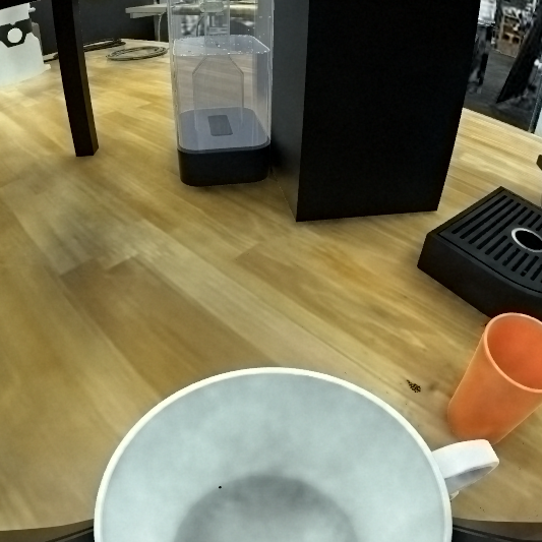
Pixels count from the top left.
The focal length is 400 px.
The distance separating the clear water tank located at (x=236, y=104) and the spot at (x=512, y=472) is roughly 291mm.
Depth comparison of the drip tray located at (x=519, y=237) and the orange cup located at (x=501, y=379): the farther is the drip tray.
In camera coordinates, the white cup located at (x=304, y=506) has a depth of 129mm.
